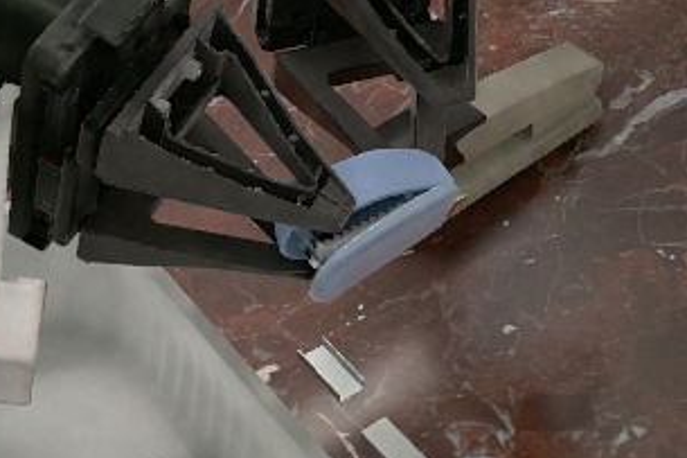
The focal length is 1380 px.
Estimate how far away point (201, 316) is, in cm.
51.1
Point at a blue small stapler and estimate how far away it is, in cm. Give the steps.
Position in the image: (402, 188)
Endpoints: (295, 259), (437, 160)
Apparent span = sqrt((437 - 295)^2 + (259 - 160)^2) = 173 px
Real span ≈ 5.8 cm
Depth = focal length * real span / apparent span = 1380 * 5.8 / 173 = 46.3 cm
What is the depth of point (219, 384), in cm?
51.9
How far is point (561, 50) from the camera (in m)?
0.673
